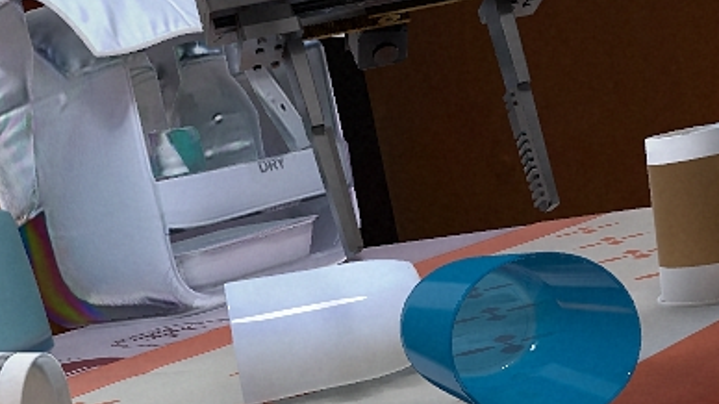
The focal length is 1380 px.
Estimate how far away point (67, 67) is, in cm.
111.8
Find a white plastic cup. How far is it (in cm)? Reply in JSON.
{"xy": [299, 343], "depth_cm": 63.6}
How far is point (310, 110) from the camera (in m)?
0.58
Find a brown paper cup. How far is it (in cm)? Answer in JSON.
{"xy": [703, 193], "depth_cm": 67.5}
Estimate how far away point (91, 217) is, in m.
1.14
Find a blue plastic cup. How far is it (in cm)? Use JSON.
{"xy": [491, 325], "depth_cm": 59.4}
